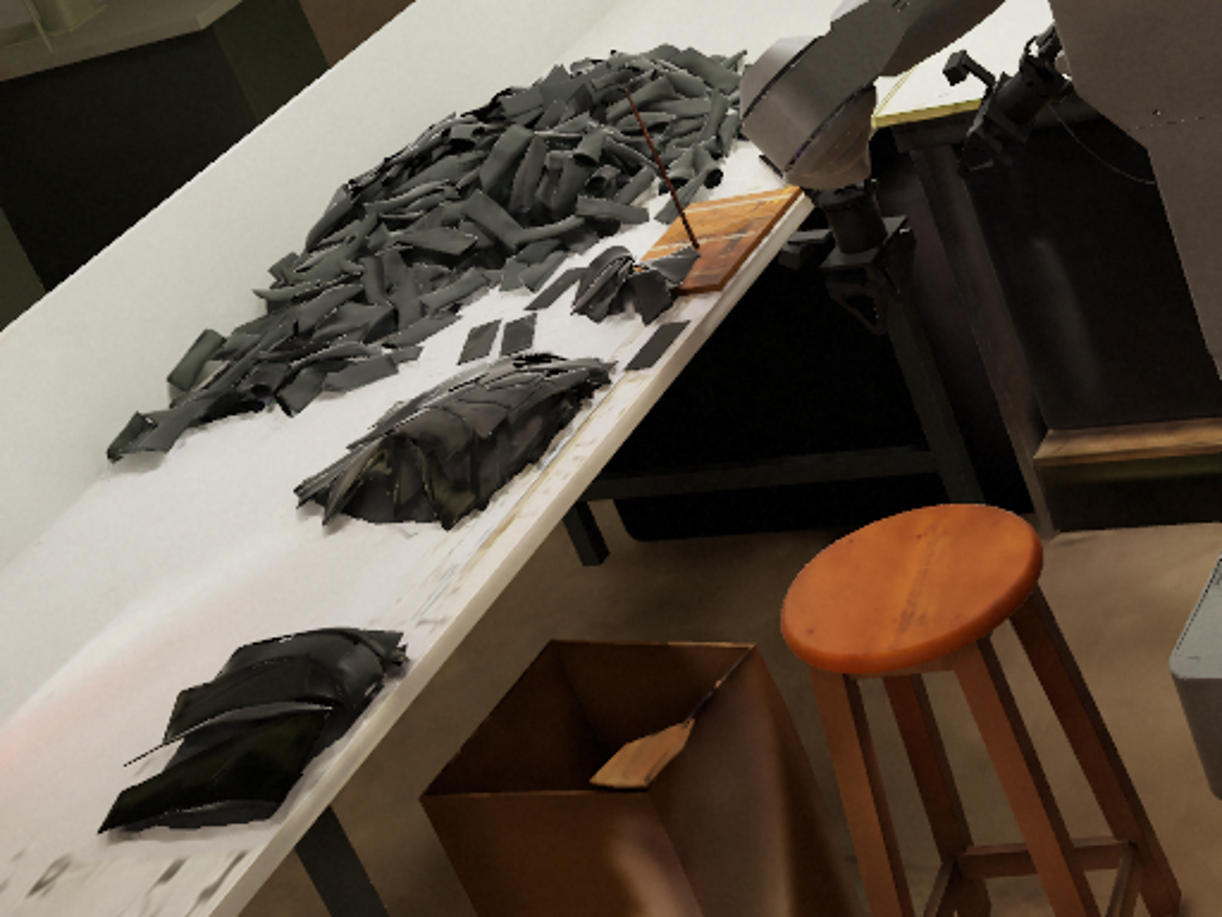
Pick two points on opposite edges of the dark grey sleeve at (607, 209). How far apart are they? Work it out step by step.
True size ≈ 10.3 cm
Edges: (577, 205), (648, 216)
Size in pixels = √((648 - 577)² + (216 - 205)²) = 72 px
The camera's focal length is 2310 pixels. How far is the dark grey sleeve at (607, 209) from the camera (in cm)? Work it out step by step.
Depth = focal length · true size / size in pixels = 2310 · 10.3 / 72 = 330.5 cm
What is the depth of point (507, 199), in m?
3.33
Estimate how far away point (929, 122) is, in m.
3.27
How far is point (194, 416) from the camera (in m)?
3.21
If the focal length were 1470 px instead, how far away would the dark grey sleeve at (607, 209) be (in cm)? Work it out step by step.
Depth = focal length · true size / size in pixels = 1470 · 10.3 / 72 = 210.3 cm
